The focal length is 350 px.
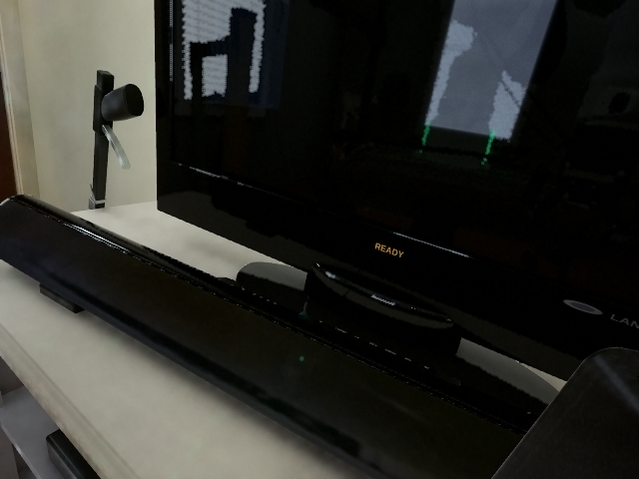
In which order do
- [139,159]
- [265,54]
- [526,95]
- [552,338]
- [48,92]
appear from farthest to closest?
[48,92], [139,159], [265,54], [552,338], [526,95]

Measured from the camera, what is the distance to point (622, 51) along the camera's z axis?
25.1 cm

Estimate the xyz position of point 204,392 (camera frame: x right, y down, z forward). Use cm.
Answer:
(-9.8, 13.0, 29.4)

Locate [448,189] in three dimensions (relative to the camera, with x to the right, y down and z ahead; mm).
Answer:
(124, -48, 333)

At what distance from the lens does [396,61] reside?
32.9cm

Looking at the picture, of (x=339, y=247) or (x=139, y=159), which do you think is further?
(x=139, y=159)

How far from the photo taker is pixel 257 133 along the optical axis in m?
0.431

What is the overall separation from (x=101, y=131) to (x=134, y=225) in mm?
160

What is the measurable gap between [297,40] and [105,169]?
1.439ft

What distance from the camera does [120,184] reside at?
101.9cm

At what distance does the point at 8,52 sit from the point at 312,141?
4.748 feet

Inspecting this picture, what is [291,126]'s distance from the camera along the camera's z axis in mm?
404

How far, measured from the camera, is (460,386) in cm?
23.1

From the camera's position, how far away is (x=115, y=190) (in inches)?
41.09

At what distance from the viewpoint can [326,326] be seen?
0.866 ft

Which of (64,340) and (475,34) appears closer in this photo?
(475,34)

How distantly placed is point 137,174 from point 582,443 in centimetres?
106.8
